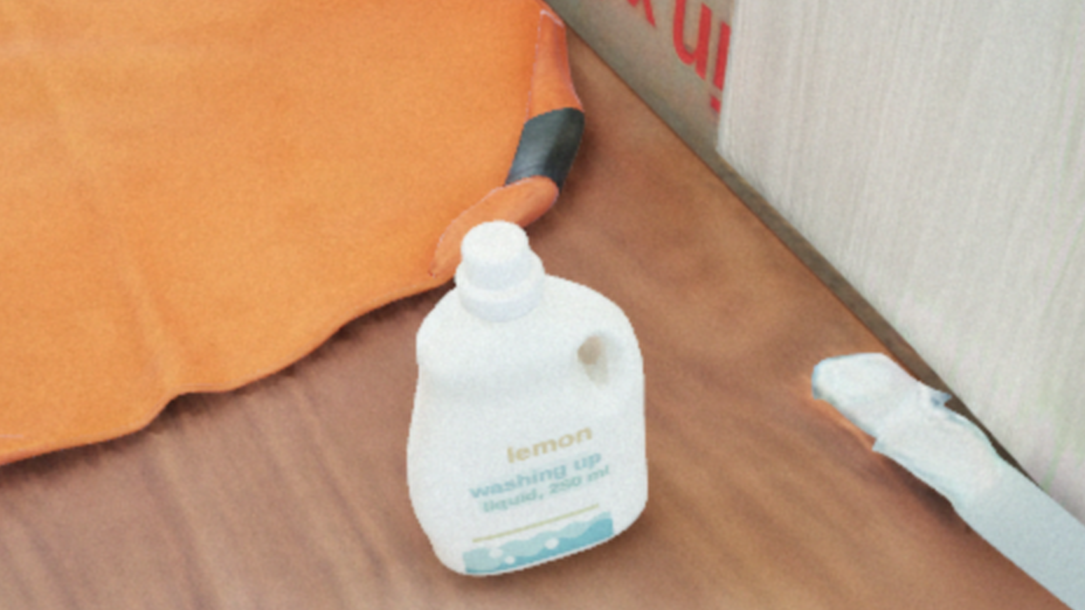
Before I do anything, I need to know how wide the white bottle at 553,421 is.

Around 5.4 cm, I'd say.

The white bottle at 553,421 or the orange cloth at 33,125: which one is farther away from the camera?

The orange cloth is deeper.

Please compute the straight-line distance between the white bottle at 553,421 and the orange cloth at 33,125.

It's about 28.0 cm.

